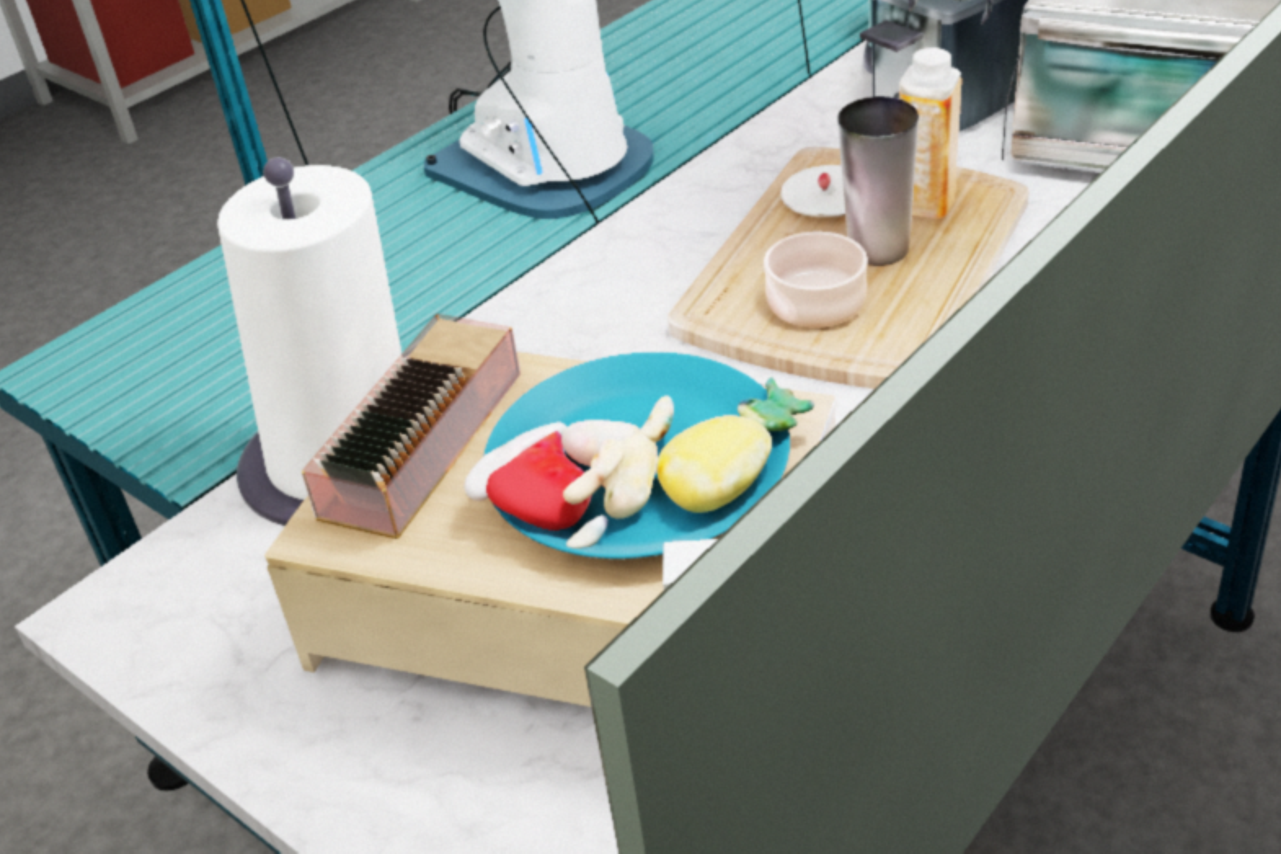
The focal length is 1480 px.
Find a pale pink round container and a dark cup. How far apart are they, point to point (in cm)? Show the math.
Pale pink round container: at (805, 291), depth ≈ 153.1 cm
Dark cup: at (867, 183), depth ≈ 158.3 cm
Offset across the image ≈ 13.6 cm
Depth offset = 158.3 - 153.1 = 5.2 cm
Distance = √(offset across the image² + depth offset²) = √(13.6² + 5.2²) = 14.6 cm
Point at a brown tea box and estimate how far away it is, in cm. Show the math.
Position in the image: (398, 510)
Edge pixels: (370, 390), (458, 457)
Size in the image = √((458 - 370)² + (457 - 390)²) = 111 px
True size ≈ 9.4 cm
Depth = focal length × true size / size in the image = 1480 × 9.4 / 111 = 125.3 cm
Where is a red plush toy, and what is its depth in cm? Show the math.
Position in the image: (532, 474)
Edge pixels: (492, 501), (579, 467)
Size in the image = √((579 - 492)² + (501 - 467)²) = 93 px
True size ≈ 7.8 cm
Depth = focal length × true size / size in the image = 1480 × 7.8 / 93 = 124.1 cm
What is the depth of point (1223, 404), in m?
1.340
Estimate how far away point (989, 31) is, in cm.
185.9
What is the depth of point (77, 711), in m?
2.334
